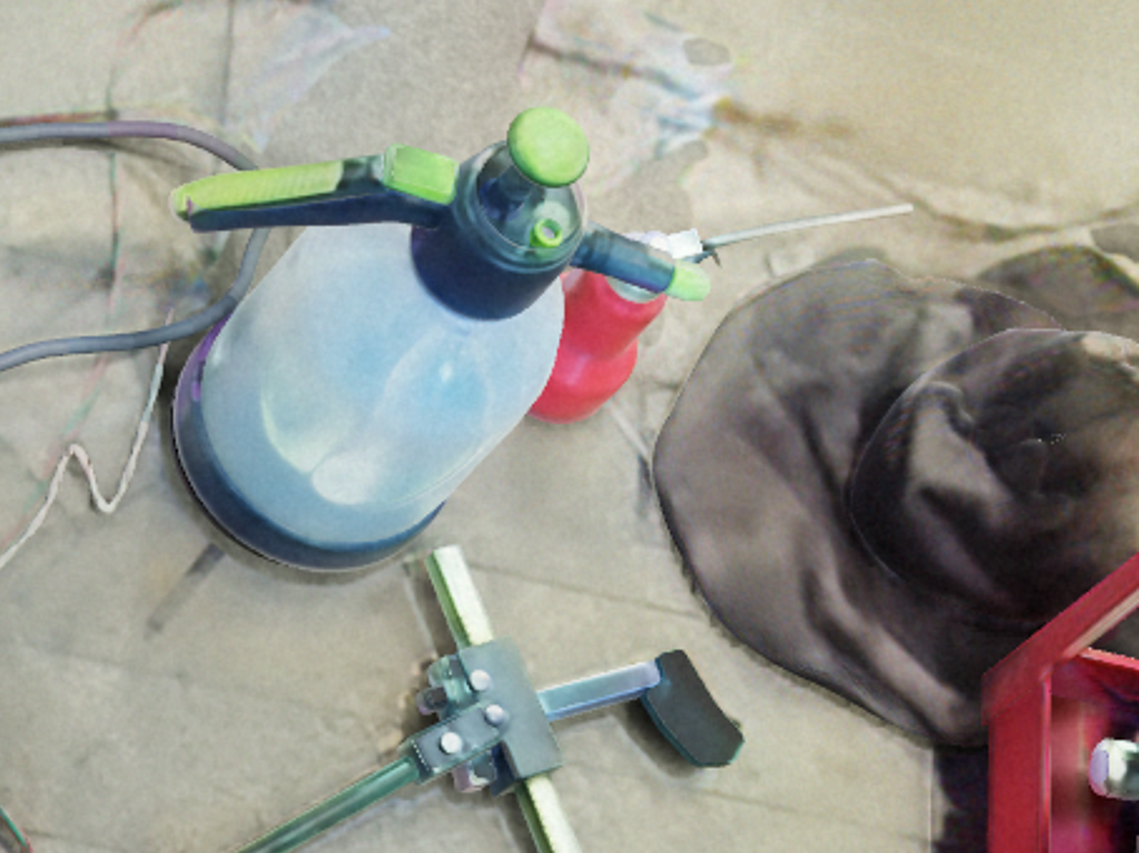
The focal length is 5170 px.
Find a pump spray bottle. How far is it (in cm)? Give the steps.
Position in the image: (370, 430)
Edge pixels: (256, 288), (468, 473)
Size in pixels = sqrt((468 - 256)**2 + (473 - 288)**2) = 281 px
Actual size ~ 14.3 cm
Depth = focal length * actual size / size in pixels = 5170 * 14.3 / 281 = 263.1 cm
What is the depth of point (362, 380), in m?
2.55
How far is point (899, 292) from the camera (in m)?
2.90
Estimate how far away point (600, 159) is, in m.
2.88
